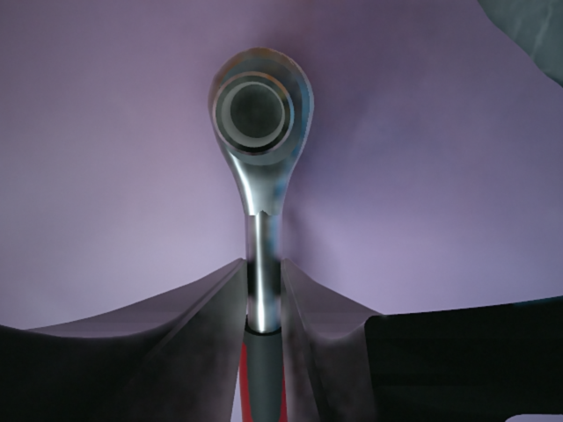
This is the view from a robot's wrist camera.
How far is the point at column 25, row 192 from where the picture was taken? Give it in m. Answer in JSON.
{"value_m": 0.138}

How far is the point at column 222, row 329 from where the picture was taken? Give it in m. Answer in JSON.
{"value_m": 0.073}

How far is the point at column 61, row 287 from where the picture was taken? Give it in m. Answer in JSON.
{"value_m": 0.151}

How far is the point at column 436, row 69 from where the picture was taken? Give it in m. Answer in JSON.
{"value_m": 0.122}

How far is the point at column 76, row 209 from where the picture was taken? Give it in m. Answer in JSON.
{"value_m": 0.140}

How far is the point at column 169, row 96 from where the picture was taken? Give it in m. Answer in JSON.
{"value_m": 0.126}

